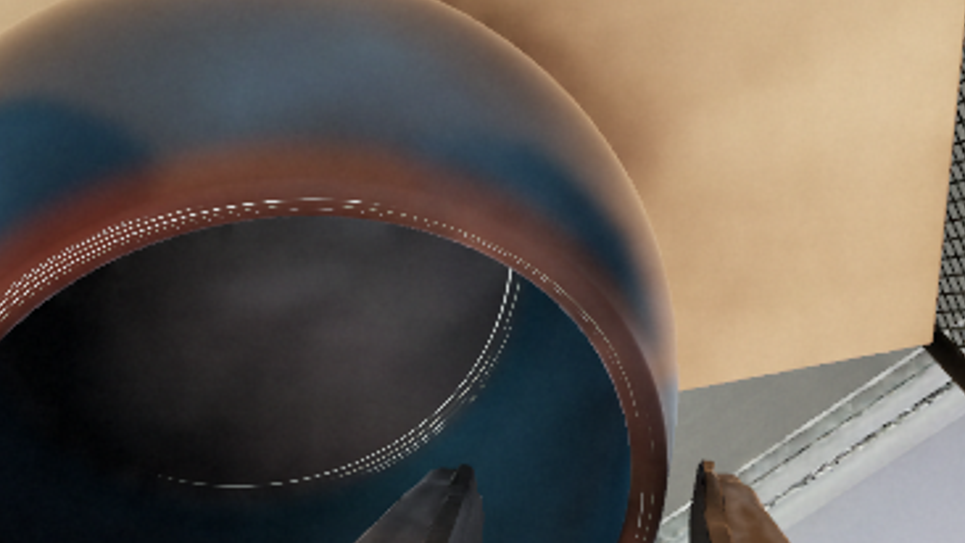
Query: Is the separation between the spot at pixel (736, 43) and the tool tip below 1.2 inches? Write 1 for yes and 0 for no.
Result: 0
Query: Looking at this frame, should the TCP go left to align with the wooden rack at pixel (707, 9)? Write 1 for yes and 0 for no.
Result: 0
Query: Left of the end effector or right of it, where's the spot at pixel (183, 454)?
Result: Left
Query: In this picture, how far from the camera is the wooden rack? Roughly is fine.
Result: 7 inches
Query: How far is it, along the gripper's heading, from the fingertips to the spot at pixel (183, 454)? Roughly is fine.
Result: 1 inch
